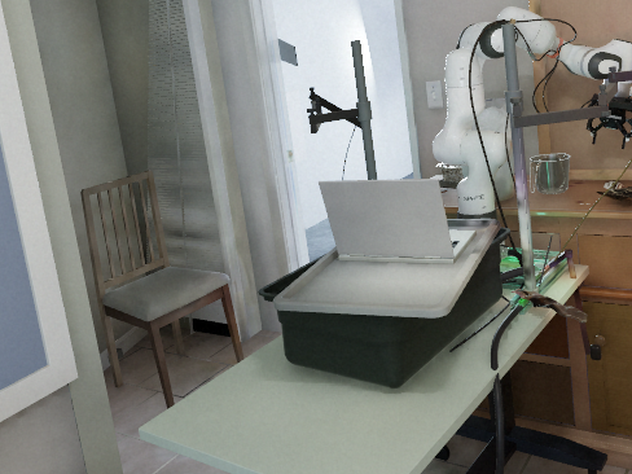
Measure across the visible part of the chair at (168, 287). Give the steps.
Actual span ≈ 60.1 cm
Edge pixels: (97, 302), (226, 275)
Span in the image = √((226 − 97)² + (302 − 275)²) = 132 px
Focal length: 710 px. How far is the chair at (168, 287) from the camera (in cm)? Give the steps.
Depth = focal length × actual span ÷ span in the image = 710 × 60.1 ÷ 132 = 323.3 cm
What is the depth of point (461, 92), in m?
2.082
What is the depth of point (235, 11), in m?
3.441
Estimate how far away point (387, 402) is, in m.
1.505
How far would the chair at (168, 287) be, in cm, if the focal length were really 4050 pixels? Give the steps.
Depth = focal length × actual span ÷ span in the image = 4050 × 60.1 ÷ 132 = 1844.0 cm
